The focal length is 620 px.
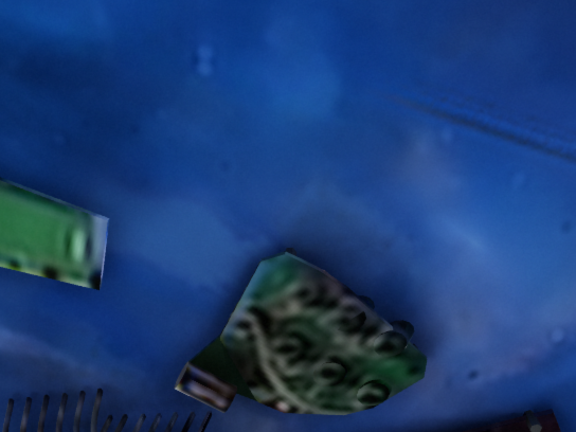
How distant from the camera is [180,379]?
13.5cm

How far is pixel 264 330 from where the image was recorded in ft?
0.46

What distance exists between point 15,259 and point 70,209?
0.056ft

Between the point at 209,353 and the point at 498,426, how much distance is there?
0.08m

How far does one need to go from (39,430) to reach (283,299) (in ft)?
0.25

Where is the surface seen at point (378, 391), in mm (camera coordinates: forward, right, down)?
(146, 22, 42)

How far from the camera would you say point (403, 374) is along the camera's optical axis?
0.15 m

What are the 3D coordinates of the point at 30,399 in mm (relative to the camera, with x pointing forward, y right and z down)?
(157, -66, 47)

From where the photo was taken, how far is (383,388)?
0.15 metres

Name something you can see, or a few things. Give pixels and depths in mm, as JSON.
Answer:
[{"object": "small green circuit board", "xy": [288, 329], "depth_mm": 140}]

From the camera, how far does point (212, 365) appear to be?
0.461 ft

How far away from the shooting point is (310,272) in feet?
0.44

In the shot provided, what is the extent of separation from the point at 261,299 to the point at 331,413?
0.123 ft

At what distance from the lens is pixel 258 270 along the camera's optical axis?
133 millimetres

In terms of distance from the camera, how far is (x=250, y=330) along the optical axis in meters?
0.14
